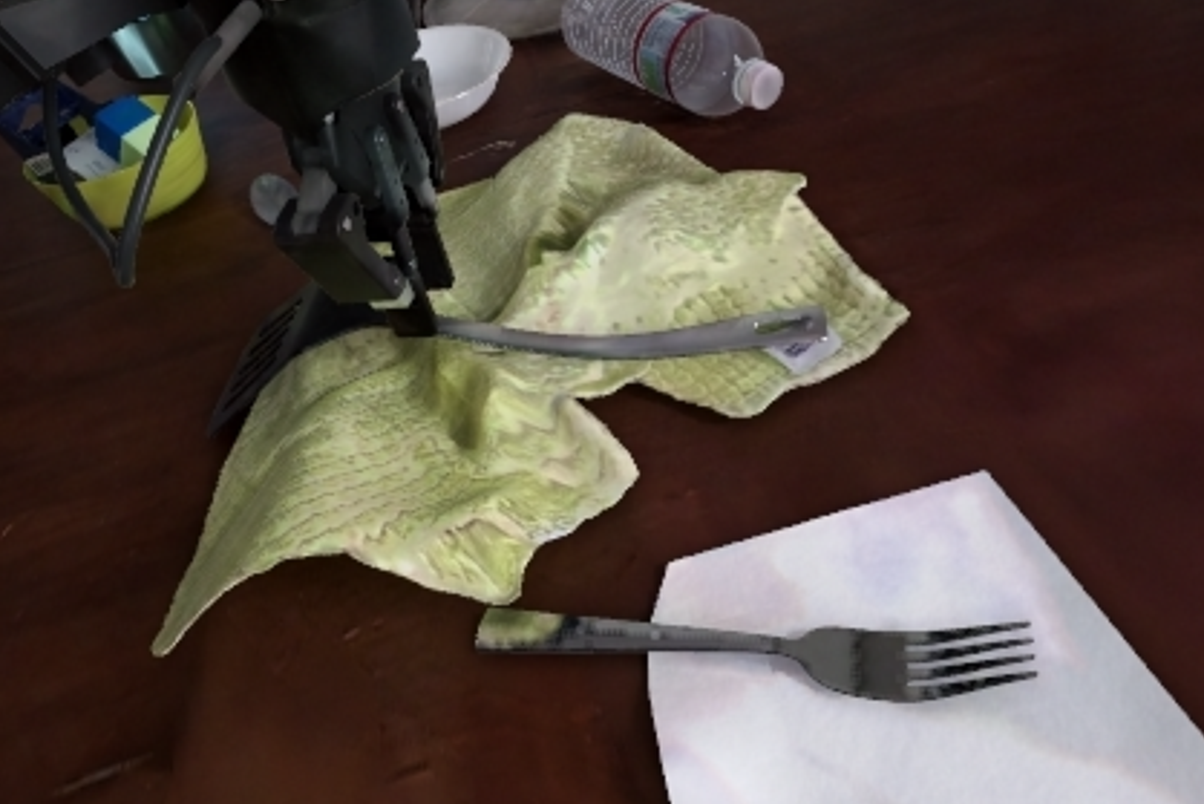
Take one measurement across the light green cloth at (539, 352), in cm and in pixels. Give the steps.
Physical size ≈ 37.5 cm
Edge pixels: (170, 607), (800, 174)
Apparent size = √((800 − 170)² + (607 − 174)²) = 764 px
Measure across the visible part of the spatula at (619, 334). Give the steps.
Physical size ≈ 18.3 cm
Edge pixels: (449, 339), (826, 330)
Apparent size = √((826 − 449)² + (339 − 330)²) = 377 px
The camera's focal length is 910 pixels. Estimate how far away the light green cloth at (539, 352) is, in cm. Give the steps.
Depth = focal length × physical size / apparent size = 910 × 37.5 / 764 = 44.7 cm
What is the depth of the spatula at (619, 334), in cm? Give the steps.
Depth = focal length × physical size / apparent size = 910 × 18.3 / 377 = 44.2 cm
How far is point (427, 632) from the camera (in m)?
0.37
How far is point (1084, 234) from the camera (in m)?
0.48
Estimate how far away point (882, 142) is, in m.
0.57
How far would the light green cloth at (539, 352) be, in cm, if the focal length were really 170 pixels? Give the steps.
Depth = focal length × physical size / apparent size = 170 × 37.5 / 764 = 8.3 cm
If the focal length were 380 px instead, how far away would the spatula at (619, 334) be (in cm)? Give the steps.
Depth = focal length × physical size / apparent size = 380 × 18.3 / 377 = 18.4 cm
